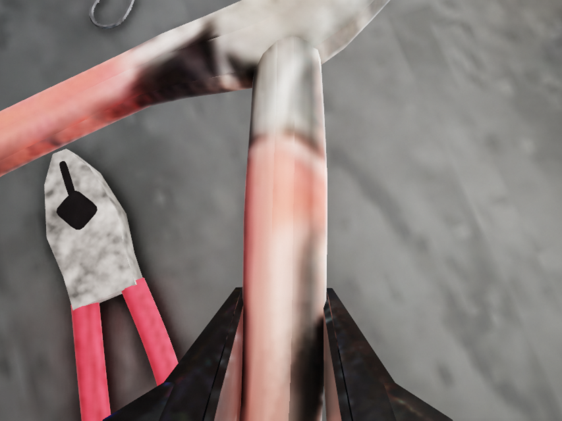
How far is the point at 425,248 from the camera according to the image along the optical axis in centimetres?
15.5

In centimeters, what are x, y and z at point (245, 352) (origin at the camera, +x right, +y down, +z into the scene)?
(-0.6, 2.4, 6.2)

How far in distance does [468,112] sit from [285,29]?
0.130 meters

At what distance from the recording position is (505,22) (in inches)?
6.78

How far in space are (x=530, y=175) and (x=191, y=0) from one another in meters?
0.180

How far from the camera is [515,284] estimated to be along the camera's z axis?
0.497 ft

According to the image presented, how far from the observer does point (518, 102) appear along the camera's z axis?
0.542 ft

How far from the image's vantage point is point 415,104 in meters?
0.167

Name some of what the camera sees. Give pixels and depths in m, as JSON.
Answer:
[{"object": "pliers", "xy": [225, 50], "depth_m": 0.070}]

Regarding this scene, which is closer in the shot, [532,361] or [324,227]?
[324,227]

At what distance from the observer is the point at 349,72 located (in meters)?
0.170

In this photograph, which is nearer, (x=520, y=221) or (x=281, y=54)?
(x=281, y=54)

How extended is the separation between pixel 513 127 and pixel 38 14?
0.234 m

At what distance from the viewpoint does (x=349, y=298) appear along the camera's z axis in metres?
0.153

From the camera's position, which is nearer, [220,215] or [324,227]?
[324,227]

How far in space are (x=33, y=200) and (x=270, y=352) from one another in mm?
154

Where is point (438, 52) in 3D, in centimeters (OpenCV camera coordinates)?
(7.6, -7.6, 17.1)

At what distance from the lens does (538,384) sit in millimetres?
145
